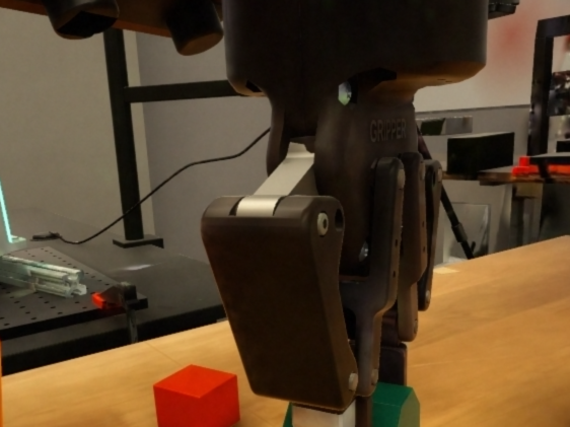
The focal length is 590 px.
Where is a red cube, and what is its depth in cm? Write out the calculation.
Pixel: (196, 400)
Endpoints: (155, 407), (239, 401)
Span in the image = √((239 − 155)² + (407 − 401)²) = 84 px
True span ≈ 4.5 cm
Distance = focal length × true span ÷ span in the image = 590 × 4.5 ÷ 84 = 31.6 cm
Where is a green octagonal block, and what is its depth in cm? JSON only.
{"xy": [392, 422], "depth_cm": 18.4}
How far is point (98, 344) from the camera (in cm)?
55.6
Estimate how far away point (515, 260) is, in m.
0.654
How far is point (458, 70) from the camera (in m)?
0.150
